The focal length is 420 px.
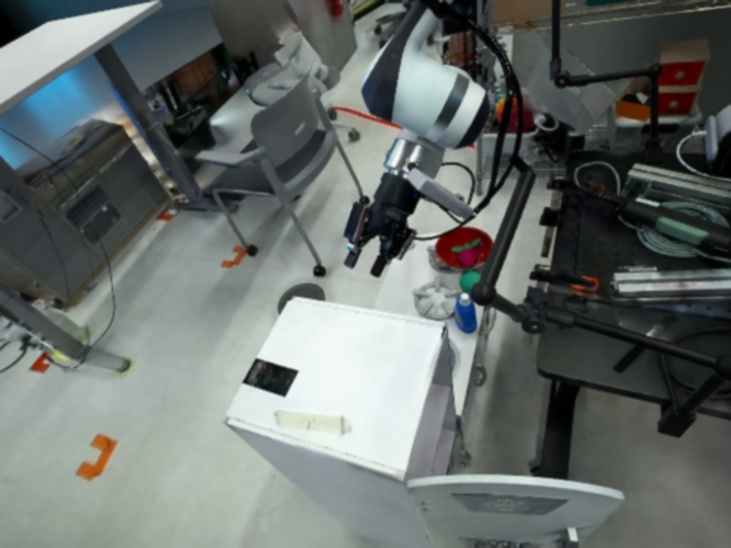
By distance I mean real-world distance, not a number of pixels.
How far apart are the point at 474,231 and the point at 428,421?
625 mm

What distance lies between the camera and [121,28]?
155.9cm

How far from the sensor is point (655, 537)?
1109 millimetres

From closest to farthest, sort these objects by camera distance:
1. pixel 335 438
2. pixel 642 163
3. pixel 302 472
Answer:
pixel 335 438, pixel 302 472, pixel 642 163

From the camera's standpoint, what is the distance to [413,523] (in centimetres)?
76.2

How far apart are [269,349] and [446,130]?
458 millimetres

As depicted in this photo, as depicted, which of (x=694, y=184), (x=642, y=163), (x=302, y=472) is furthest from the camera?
(x=642, y=163)

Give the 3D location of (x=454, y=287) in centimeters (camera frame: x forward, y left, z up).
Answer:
(119.8, -25.0, -3.8)

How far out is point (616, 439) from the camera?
1.27 metres

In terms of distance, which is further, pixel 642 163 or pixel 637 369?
pixel 642 163

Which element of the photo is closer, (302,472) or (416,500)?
(416,500)

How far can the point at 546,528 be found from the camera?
63.4cm

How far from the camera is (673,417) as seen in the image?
0.60m

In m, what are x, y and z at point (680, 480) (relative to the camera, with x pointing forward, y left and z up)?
(1.180, -0.852, -0.560)

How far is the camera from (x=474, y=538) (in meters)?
0.74

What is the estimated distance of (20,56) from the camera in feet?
5.27

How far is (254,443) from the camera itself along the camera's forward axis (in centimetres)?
69.8

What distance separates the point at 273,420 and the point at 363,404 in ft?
0.47

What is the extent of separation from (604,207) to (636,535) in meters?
0.87

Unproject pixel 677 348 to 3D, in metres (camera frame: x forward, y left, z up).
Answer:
(0.478, -0.341, -0.082)

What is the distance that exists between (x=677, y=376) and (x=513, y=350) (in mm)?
908

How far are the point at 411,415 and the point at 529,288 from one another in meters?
0.24

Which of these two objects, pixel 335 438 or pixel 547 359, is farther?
pixel 547 359
